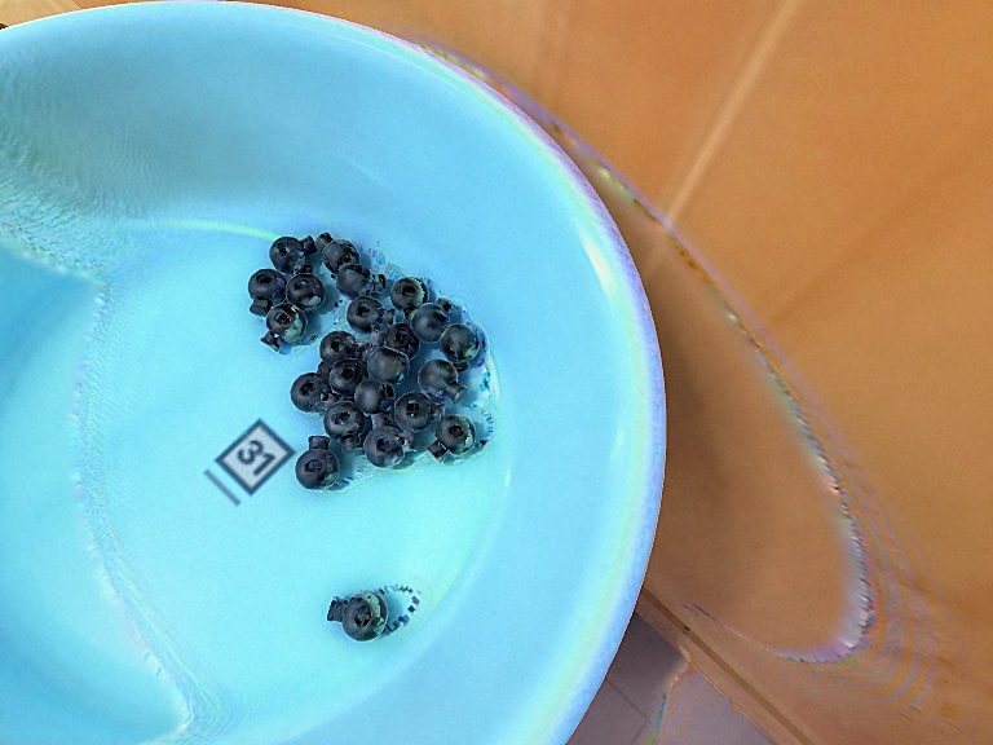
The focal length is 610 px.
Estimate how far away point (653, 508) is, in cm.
17.6
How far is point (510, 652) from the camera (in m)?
0.18
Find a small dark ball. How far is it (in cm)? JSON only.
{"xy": [455, 442], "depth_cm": 25.6}
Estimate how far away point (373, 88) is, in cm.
24.2
